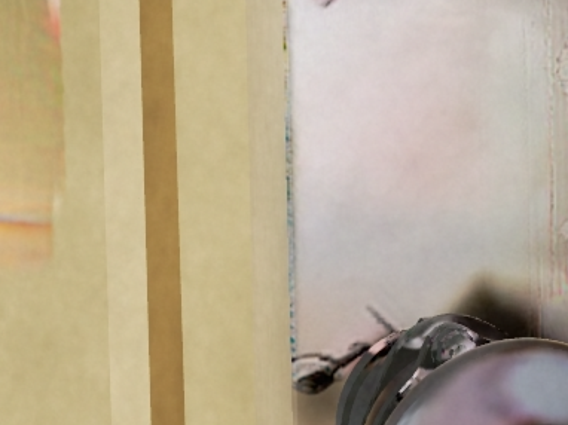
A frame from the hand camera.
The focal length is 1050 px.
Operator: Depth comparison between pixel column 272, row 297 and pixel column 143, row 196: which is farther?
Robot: pixel column 143, row 196
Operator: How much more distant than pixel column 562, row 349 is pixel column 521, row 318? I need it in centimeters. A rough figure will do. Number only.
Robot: 14
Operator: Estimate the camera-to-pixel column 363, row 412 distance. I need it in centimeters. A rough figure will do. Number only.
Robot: 51
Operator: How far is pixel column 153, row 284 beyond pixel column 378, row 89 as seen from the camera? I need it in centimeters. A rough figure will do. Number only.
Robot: 17
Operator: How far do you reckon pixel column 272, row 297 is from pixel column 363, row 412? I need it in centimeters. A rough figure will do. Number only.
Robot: 13
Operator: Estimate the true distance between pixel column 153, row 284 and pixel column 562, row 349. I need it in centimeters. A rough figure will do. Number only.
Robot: 36
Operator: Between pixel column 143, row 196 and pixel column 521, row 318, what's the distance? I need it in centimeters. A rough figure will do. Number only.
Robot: 28
